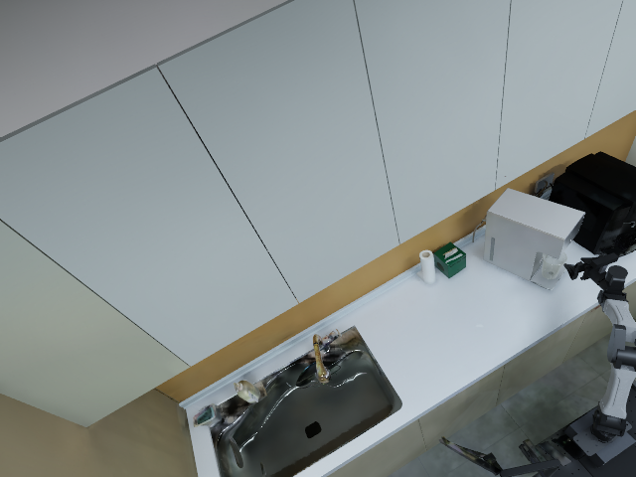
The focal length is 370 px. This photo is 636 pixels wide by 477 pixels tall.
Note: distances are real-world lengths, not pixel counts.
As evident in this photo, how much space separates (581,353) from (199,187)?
2.544 metres

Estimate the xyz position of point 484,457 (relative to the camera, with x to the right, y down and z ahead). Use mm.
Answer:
(579, 763, 1275)

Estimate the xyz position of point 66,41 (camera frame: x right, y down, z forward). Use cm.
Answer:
(-42.0, -32.9, 61.0)

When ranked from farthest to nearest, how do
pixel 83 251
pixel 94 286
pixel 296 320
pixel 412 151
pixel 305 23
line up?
pixel 296 320 → pixel 412 151 → pixel 94 286 → pixel 83 251 → pixel 305 23

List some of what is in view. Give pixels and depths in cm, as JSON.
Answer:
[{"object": "soap bottle", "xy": [246, 390], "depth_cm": 170.9}, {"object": "sink faucet", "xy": [321, 372], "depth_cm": 151.9}, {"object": "green tissue box", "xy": [448, 266], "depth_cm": 184.5}, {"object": "sponge holder", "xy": [210, 423], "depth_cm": 174.8}, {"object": "water dispenser", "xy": [512, 237], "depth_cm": 165.2}, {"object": "white paper towel roll", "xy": [425, 259], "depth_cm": 177.4}]

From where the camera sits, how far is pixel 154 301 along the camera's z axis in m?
0.987

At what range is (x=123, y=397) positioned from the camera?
45.72 inches

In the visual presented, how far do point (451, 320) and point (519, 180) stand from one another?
82.4 cm

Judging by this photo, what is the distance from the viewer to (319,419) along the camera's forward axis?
6.051ft

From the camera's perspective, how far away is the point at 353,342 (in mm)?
1851

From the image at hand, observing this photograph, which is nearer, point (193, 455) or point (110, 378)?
point (110, 378)

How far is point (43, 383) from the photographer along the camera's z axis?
99.1cm

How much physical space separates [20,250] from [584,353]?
2828 millimetres

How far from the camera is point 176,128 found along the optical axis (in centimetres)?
74.9

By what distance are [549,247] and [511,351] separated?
1.557 feet

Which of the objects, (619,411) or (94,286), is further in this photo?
(619,411)

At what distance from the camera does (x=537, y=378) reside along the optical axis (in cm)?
209.6

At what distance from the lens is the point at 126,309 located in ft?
3.162
